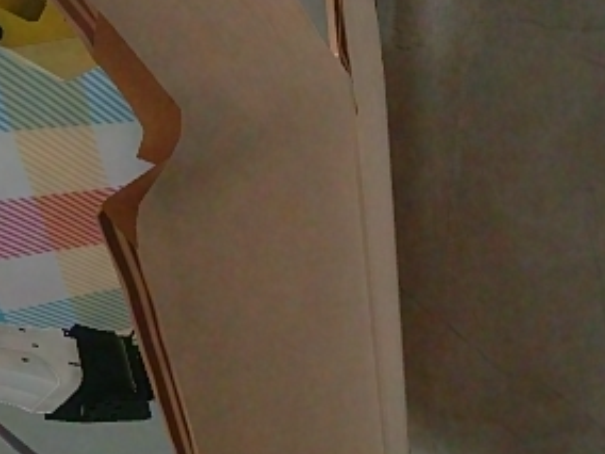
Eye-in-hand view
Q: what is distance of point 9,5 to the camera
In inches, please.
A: 7 inches.
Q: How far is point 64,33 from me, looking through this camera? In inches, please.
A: 7 inches.
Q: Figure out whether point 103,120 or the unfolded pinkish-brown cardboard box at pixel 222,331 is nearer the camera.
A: The unfolded pinkish-brown cardboard box at pixel 222,331.
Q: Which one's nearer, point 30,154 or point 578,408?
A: Point 578,408.
